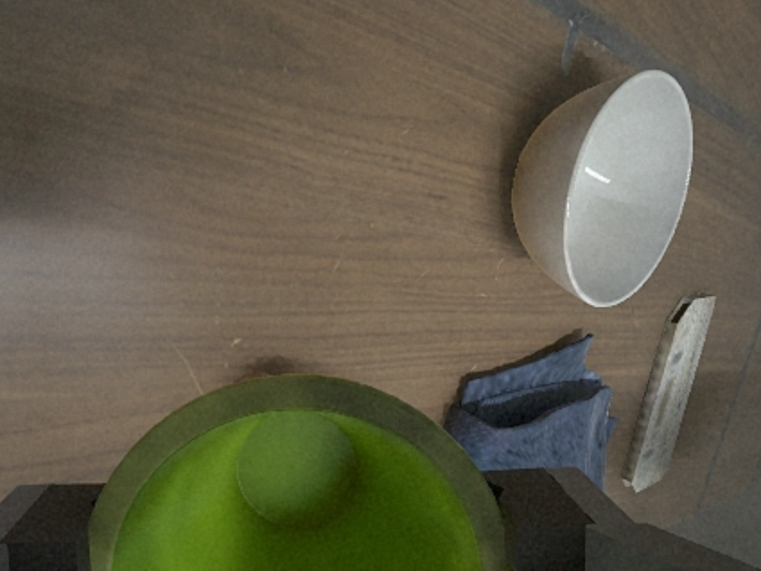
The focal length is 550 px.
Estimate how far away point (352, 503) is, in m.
0.104
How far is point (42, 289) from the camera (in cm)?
21.4
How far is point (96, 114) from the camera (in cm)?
21.0
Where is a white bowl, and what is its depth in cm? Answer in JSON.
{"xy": [591, 169], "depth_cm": 38.7}
